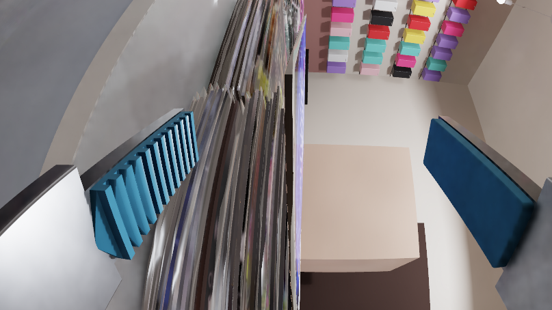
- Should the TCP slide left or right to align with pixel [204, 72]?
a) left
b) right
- a
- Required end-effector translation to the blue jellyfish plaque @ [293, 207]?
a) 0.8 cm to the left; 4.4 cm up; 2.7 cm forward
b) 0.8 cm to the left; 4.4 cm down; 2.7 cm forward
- b
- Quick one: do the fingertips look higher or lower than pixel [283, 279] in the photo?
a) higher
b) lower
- a
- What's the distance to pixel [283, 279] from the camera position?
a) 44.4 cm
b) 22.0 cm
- b
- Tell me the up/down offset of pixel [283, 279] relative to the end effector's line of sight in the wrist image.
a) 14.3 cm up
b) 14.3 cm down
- b
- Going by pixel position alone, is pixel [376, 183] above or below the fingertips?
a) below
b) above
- a
